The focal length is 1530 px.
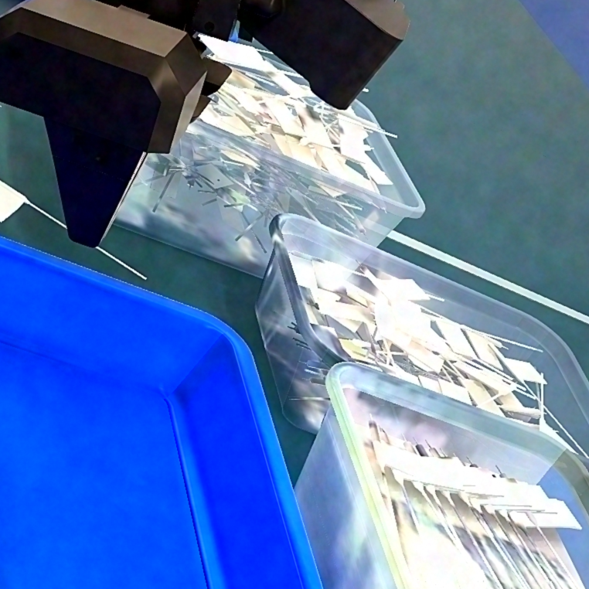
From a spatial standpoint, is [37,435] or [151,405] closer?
[37,435]

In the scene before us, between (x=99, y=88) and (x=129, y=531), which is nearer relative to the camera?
(x=99, y=88)

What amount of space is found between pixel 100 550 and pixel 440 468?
129 mm

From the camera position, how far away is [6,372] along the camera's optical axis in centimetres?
56.3

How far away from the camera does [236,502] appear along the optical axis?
21.45 inches

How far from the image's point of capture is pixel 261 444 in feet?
1.825

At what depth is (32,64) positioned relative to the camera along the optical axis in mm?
440

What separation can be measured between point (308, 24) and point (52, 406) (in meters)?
0.171

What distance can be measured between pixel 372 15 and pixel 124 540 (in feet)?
0.635

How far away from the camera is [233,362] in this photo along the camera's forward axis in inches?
23.52

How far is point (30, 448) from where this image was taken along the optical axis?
53.3 cm

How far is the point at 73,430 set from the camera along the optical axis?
21.89 inches

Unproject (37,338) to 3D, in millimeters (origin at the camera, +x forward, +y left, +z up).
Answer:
(586, 98, -17)

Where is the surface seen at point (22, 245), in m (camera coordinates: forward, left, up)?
(0.581, 0.103, 0.019)

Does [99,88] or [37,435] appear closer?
[99,88]

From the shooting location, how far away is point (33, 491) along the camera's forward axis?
0.515m

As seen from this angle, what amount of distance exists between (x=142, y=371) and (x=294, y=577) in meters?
0.135
